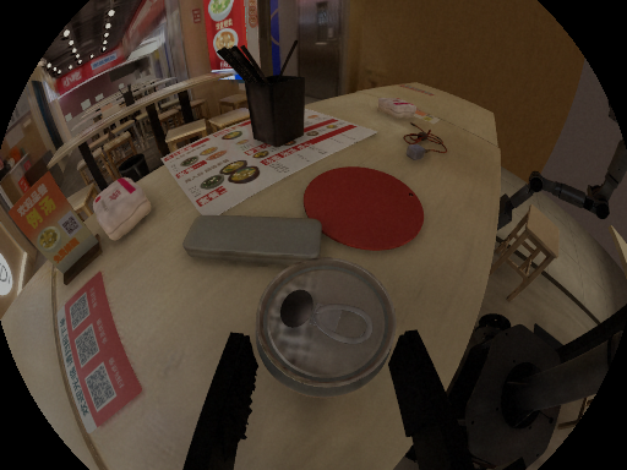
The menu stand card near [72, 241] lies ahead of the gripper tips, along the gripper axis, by 0.112 meters.
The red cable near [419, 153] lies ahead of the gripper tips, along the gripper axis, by 0.353 meters.
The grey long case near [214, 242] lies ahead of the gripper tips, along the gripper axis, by 0.142 meters.
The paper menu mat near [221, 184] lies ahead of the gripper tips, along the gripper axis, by 0.275 meters.
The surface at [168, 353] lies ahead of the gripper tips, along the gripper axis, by 0.037 meters.
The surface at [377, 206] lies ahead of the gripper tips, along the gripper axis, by 0.221 meters.
